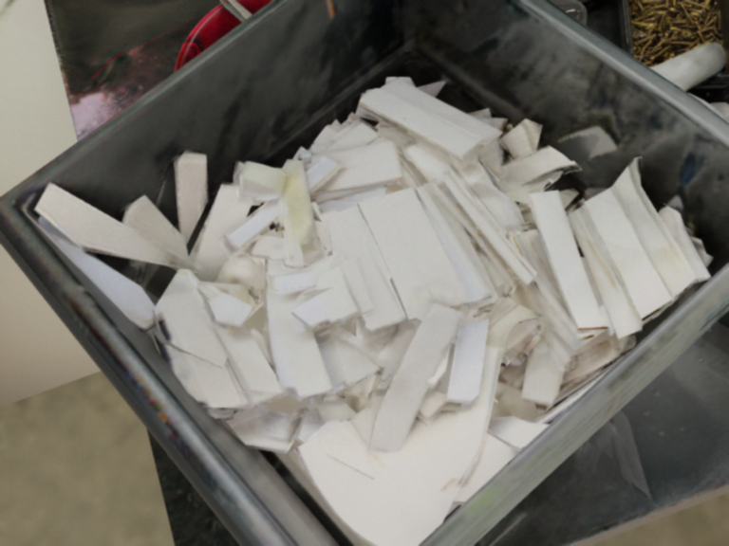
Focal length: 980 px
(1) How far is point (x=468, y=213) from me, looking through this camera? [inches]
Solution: About 26.9 inches
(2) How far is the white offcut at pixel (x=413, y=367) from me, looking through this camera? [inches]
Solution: About 25.0 inches
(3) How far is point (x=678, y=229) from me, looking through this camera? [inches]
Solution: About 25.6 inches
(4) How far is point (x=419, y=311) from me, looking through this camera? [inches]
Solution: About 25.4 inches
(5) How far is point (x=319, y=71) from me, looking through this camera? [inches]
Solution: About 29.5 inches
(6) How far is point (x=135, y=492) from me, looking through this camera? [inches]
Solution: About 75.0 inches
